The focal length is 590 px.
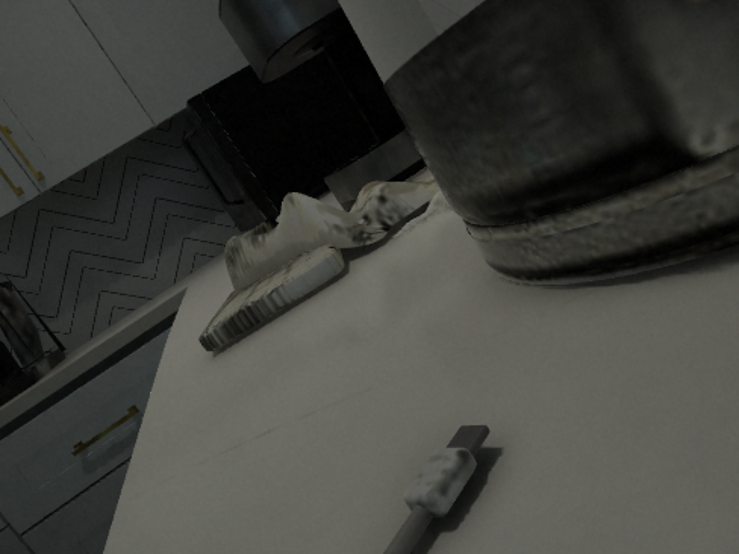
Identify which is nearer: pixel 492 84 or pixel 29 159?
pixel 492 84

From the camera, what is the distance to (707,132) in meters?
0.111

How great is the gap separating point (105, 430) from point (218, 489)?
1.180 meters

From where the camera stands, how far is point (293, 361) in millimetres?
234

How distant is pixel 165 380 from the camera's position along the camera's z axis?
14.21 inches

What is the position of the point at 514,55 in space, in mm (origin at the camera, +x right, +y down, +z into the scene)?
(30, -46, 122)

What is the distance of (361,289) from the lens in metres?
0.277

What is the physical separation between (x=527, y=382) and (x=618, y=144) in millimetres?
51

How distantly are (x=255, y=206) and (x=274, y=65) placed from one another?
2.347 ft

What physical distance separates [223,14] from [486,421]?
0.596 m

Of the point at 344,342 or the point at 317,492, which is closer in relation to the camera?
the point at 317,492

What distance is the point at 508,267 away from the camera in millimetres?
167

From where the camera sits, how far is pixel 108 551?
165 millimetres

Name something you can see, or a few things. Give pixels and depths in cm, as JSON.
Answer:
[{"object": "cable", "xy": [441, 495], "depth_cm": 9.3}]

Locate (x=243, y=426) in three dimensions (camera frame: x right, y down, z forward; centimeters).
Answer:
(-4.3, 5.0, 19.6)

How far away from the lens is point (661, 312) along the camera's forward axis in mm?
114

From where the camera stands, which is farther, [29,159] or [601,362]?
[29,159]

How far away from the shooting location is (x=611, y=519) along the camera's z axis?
0.077 m
